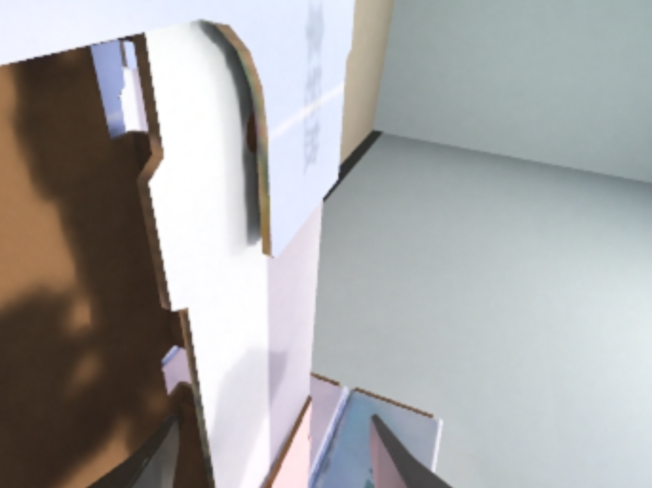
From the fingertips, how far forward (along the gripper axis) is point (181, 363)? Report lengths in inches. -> 12.7
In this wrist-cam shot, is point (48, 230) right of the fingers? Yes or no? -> No
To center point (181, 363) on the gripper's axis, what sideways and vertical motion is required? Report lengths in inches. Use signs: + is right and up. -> (-4.4, -3.5)
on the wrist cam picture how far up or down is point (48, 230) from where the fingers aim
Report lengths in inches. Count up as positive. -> +2.7
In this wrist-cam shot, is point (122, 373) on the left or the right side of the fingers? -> left
